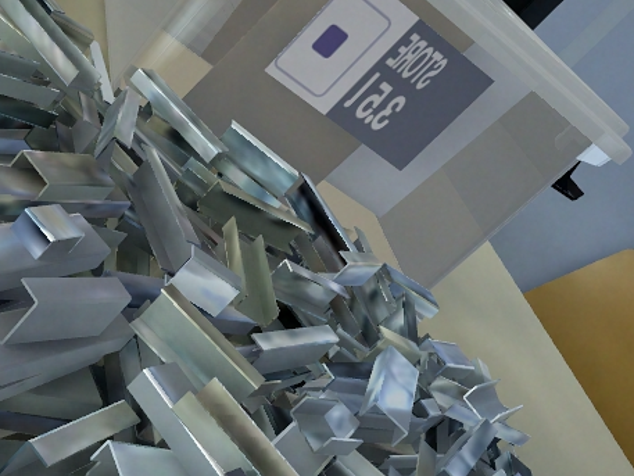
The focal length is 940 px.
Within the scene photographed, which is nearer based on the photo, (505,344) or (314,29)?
(314,29)

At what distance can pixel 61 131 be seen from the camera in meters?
0.276

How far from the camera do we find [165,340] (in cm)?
21.9

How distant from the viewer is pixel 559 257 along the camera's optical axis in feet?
5.088

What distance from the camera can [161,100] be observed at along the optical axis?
36.9 cm

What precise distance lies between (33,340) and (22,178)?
0.233 feet

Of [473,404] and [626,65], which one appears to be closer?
[473,404]

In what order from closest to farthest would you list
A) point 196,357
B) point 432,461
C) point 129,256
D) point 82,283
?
point 82,283
point 196,357
point 432,461
point 129,256

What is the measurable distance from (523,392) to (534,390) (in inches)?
0.82

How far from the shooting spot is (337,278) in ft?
1.131

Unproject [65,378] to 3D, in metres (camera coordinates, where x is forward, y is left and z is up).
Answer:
(0.204, 0.055, -0.031)

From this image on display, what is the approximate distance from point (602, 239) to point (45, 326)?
1416mm

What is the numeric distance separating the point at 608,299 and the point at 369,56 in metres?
1.044

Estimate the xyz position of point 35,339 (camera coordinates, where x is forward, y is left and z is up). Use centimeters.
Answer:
(18.2, 5.5, -2.0)

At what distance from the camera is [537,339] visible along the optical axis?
63.6 cm

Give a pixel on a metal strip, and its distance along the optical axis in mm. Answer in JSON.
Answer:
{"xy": [221, 433], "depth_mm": 186}

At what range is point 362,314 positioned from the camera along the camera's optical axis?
13.92 inches

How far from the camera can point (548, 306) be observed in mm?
1394
